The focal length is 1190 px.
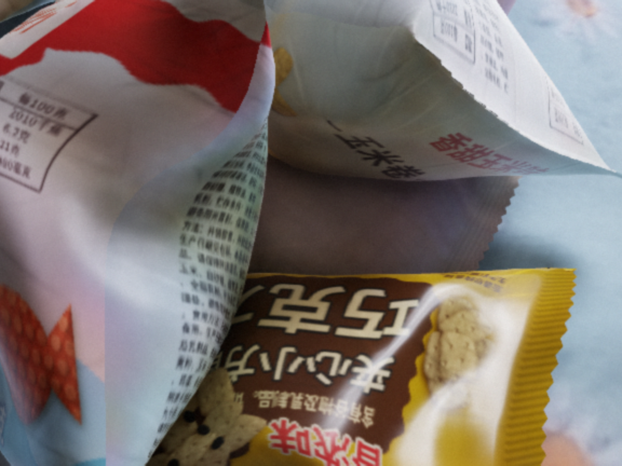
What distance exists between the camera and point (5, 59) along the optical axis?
0.722ft

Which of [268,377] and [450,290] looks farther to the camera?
[450,290]

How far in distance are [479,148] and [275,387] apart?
0.082 metres

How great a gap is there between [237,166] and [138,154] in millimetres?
23

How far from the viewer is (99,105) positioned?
0.220 meters

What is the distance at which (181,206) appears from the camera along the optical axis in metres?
0.232

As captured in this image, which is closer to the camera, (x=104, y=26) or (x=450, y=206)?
(x=104, y=26)

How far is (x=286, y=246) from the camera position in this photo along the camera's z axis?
28.6 cm

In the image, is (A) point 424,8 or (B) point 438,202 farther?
(B) point 438,202

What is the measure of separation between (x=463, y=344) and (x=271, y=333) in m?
0.041

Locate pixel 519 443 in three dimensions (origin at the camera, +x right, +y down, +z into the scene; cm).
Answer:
(4.2, 4.2, 23.5)

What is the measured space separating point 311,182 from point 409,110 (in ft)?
0.169

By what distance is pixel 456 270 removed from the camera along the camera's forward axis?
304 mm

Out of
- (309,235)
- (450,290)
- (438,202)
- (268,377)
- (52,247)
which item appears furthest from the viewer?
(438,202)

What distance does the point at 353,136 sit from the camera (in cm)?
27.5

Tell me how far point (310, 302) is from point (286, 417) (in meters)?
0.033

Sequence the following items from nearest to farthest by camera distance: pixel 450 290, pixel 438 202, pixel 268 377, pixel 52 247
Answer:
pixel 52 247, pixel 268 377, pixel 450 290, pixel 438 202

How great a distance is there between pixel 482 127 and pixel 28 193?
0.103 metres

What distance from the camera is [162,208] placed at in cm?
22.9

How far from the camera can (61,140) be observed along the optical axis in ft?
0.721

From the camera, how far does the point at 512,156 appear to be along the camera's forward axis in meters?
0.290

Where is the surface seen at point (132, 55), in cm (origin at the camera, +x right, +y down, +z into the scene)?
(-3.3, -3.3, 22.0)

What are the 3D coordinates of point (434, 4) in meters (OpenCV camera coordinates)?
(0.025, -0.046, 0.238)
